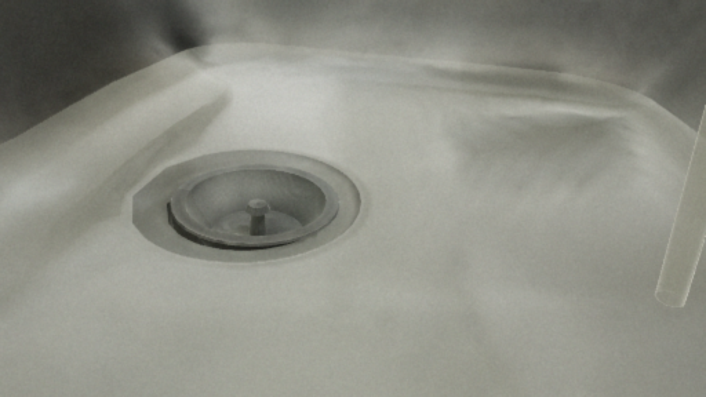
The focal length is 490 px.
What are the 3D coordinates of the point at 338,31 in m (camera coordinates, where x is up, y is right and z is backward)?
(0.124, -0.011, -0.360)

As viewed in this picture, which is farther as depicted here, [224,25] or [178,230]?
[224,25]

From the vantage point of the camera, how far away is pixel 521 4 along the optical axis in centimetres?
34.4

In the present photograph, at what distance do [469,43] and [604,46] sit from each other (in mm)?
91

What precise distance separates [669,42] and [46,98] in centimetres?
34.7

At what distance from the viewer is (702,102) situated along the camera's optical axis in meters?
0.26

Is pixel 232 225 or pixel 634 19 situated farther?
pixel 634 19

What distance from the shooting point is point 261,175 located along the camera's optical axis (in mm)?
239

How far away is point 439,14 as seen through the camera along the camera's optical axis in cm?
35.2

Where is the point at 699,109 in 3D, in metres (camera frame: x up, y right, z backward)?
(0.048, 0.186, -0.262)

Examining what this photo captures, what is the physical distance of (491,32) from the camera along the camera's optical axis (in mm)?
353

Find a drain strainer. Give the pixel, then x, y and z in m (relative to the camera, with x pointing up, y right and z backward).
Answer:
(197, 206), at (-0.003, -0.069, -0.217)

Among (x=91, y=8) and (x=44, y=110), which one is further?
(x=91, y=8)

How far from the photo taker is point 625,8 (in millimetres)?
324

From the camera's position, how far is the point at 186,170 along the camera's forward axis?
0.23 m

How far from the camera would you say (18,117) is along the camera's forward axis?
0.648ft

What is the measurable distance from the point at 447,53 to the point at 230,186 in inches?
8.01

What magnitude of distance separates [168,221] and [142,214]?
1.1cm
